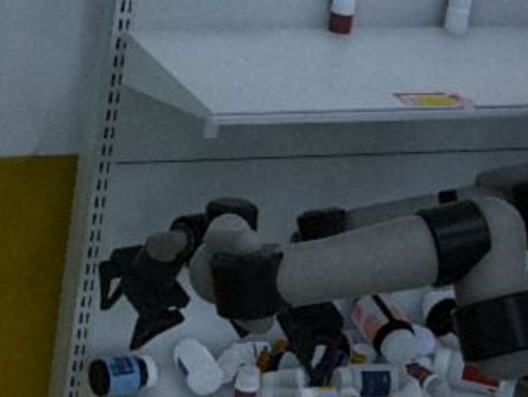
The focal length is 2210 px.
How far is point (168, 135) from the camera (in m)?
2.94
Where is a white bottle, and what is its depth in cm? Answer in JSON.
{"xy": [201, 377], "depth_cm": 303.3}
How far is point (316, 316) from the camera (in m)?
2.91
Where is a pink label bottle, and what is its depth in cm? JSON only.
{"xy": [399, 342], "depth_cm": 308.9}
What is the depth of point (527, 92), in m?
2.82
